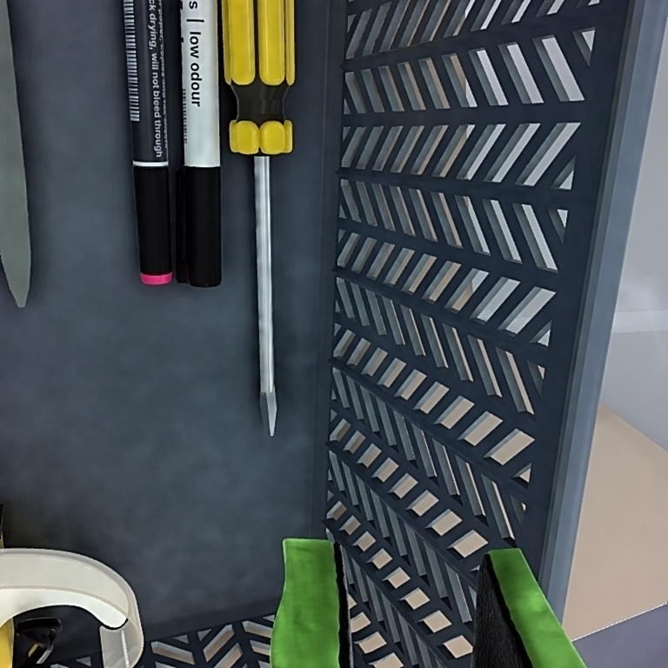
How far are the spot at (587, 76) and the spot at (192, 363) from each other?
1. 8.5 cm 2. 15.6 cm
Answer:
2. 15.6 cm
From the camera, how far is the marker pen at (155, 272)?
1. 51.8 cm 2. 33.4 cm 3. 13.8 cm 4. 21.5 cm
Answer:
4. 21.5 cm
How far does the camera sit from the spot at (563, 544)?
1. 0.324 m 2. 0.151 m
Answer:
2. 0.151 m
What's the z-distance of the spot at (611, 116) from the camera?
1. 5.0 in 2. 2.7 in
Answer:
1. 5.0 in
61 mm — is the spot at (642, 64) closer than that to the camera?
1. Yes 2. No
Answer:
2. No
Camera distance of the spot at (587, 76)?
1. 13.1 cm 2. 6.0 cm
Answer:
1. 13.1 cm
